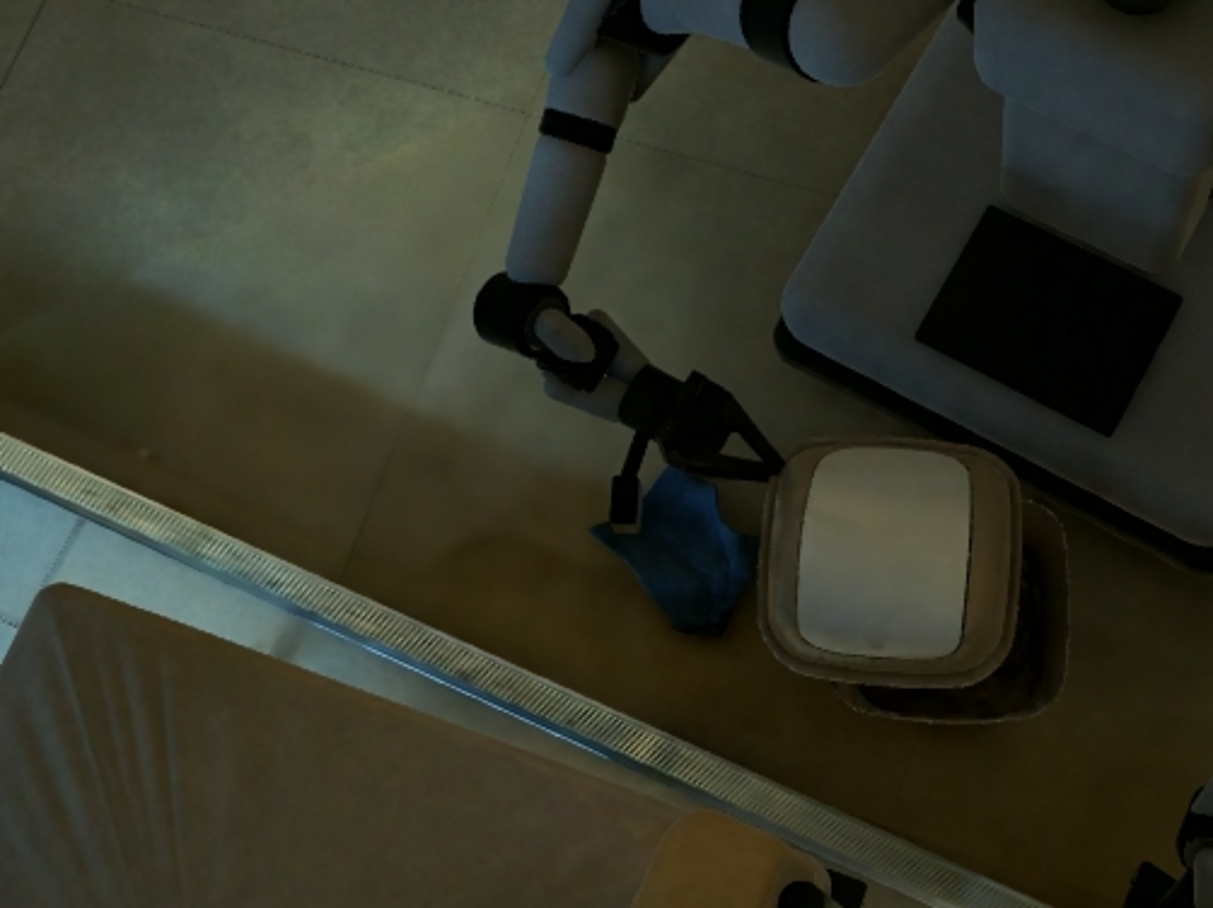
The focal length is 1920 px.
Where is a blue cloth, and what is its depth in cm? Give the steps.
Pixel: (706, 561)
Endpoints: (647, 589), (724, 523)
Span in pixels = √((724 − 647)² + (589 − 523)²) = 101 px
Real span ≈ 9.7 cm
Depth = focal length × real span / span in pixels = 1920 × 9.7 / 101 = 184.4 cm
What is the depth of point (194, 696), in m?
1.38
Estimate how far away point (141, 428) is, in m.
2.01
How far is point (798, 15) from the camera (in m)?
1.35
